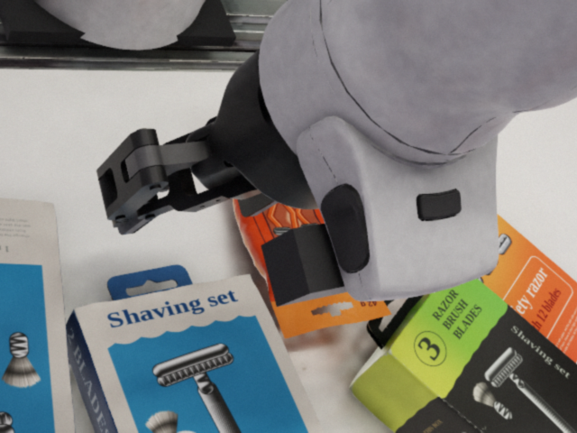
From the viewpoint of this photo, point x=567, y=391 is 57.9cm away.
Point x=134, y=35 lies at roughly 65.2cm from the camera.
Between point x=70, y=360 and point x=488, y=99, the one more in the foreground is point x=488, y=99.
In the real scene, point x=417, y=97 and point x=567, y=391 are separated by 33.9cm, point to point.
